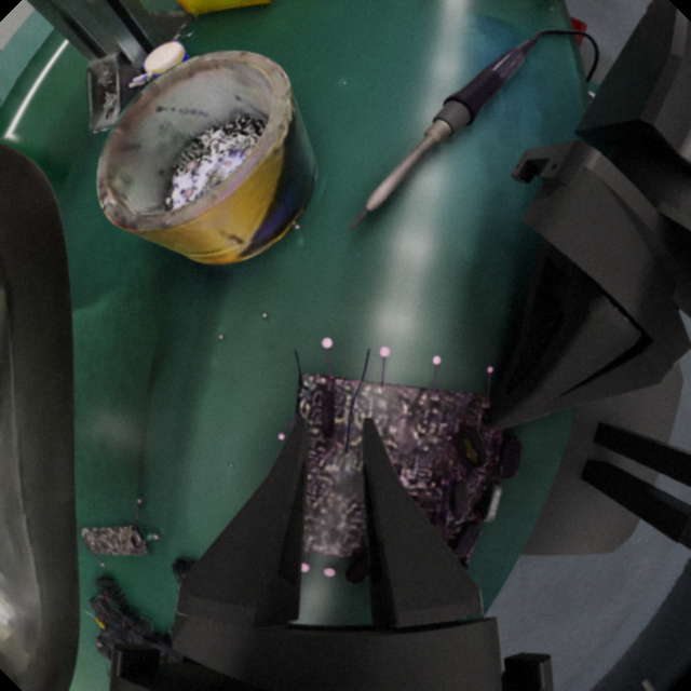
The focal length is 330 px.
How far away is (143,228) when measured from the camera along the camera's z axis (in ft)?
0.313

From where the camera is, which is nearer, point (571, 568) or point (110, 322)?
point (110, 322)

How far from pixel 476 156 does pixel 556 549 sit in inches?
36.35

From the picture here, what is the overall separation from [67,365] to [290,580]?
3.92 inches

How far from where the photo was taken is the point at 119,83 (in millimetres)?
134

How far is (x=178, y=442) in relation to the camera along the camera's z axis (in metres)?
0.155

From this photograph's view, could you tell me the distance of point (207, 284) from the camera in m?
0.153

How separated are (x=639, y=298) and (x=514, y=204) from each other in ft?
0.320

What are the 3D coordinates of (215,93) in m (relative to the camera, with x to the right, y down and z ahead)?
(-0.064, -0.125, 0.118)

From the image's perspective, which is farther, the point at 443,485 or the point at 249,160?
the point at 443,485

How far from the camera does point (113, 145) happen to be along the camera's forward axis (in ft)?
0.326

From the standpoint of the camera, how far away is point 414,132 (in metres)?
0.145

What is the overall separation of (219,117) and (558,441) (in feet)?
0.820

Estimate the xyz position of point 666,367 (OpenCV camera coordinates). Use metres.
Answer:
(0.101, 0.007, 0.067)

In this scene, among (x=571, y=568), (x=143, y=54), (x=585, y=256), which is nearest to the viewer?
(x=585, y=256)

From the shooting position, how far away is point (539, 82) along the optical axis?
5.41 inches

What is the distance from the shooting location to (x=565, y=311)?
88mm

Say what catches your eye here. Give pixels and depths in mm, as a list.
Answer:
- soldering iron [462, 114]: 127 mm
- round hollow cup [135, 187]: 120 mm
